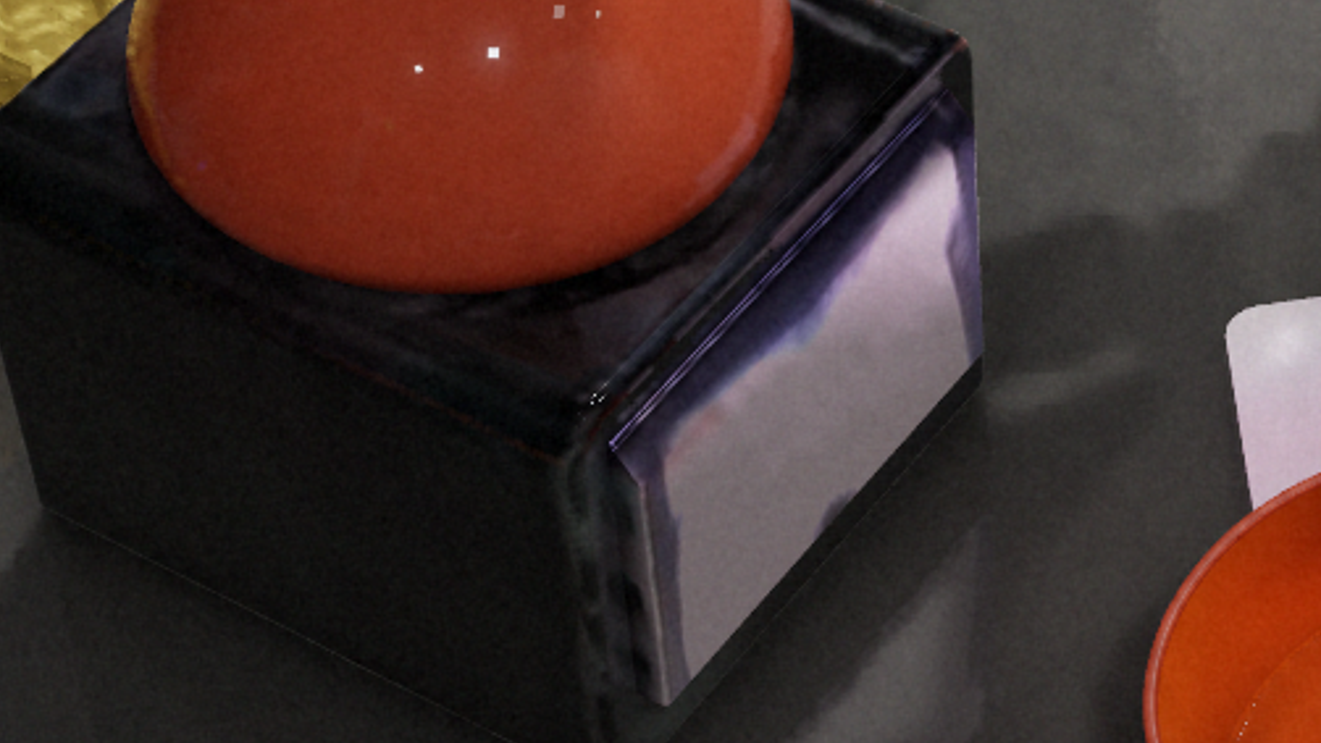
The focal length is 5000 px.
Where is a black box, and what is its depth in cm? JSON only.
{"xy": [447, 303], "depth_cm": 66.0}
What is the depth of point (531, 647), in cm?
68.3
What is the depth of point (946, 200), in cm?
70.3
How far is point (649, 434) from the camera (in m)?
0.66
